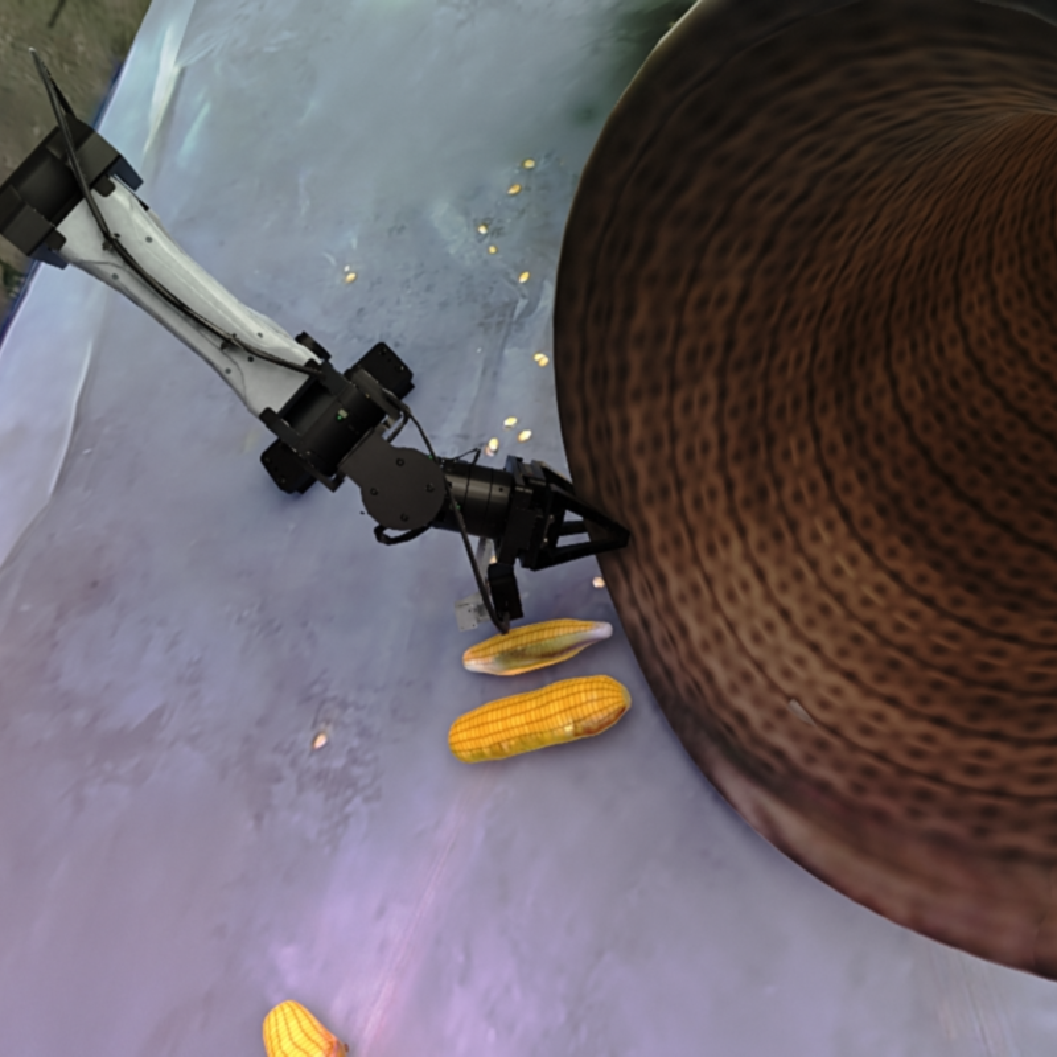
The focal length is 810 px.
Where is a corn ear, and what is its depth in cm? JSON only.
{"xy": [525, 656], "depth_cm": 72.4}
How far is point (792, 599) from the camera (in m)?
0.643
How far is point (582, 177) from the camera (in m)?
0.437
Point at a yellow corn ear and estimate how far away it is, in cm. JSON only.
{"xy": [580, 718], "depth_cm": 67.1}
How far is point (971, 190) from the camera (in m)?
0.584
